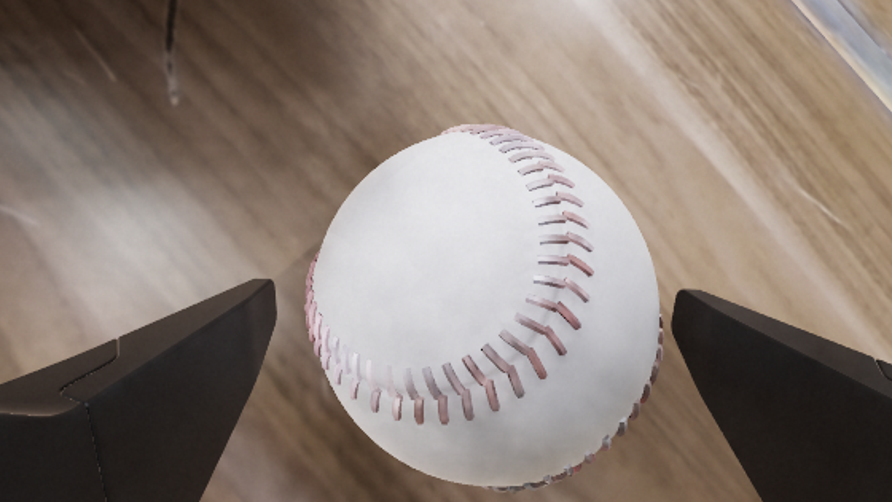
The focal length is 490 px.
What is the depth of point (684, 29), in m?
0.182
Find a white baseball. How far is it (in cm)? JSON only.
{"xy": [494, 322], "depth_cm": 7.4}
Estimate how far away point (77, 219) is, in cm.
13.1
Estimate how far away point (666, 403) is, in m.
0.154
